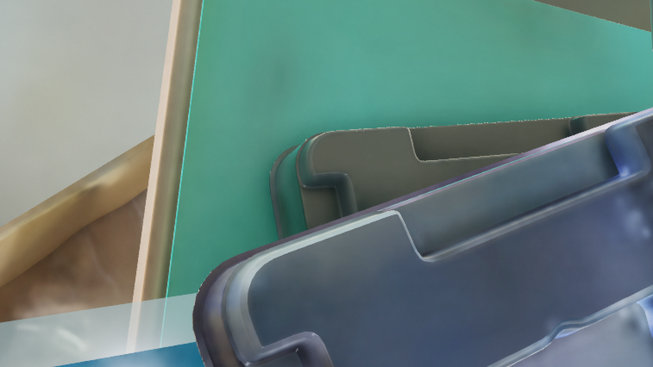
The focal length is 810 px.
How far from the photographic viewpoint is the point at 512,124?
0.755 ft

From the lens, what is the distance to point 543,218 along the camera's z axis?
0.14 meters

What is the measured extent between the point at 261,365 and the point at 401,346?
22mm

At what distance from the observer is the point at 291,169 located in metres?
0.21

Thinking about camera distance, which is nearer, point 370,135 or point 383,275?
point 383,275

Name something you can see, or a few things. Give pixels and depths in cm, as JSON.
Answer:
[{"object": "clear backing sheet", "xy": [172, 313], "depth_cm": 19.5}]

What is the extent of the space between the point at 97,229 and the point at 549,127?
564mm

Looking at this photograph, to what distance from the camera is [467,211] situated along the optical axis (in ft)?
0.48

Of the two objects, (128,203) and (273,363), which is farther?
(128,203)

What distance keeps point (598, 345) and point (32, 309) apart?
0.64 meters

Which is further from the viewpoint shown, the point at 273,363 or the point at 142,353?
the point at 142,353

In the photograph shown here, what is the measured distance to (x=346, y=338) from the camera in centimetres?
12.5

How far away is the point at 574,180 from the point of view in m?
0.16

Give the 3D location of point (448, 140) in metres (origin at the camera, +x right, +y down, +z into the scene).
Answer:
(0.033, -0.012, 0.221)

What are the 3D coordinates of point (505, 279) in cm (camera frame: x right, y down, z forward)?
(3.1, 1.7, 13.8)

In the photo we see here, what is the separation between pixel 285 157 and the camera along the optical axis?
0.719ft

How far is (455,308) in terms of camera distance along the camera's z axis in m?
0.13

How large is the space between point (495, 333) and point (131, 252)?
65.4 cm
